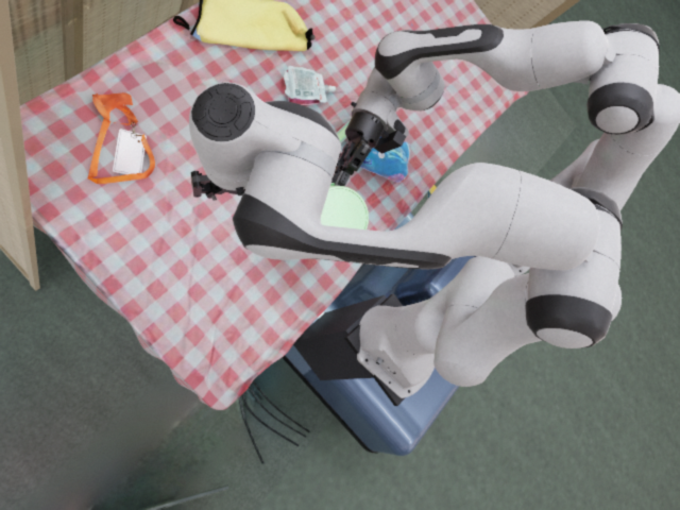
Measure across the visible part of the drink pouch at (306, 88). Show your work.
Physical size ≈ 8.6 cm
Endpoints: (306, 69), (306, 105)
Size in the image = 105 − 69 = 36 px
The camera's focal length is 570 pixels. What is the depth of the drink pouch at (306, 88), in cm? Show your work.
Depth = focal length × physical size ÷ size in the image = 570 × 8.6 ÷ 36 = 136.2 cm
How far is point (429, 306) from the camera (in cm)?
112.5
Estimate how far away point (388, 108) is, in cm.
122.0
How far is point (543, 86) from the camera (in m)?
1.042
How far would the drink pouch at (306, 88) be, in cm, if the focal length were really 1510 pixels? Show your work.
Depth = focal length × physical size ÷ size in the image = 1510 × 8.6 ÷ 36 = 360.7 cm
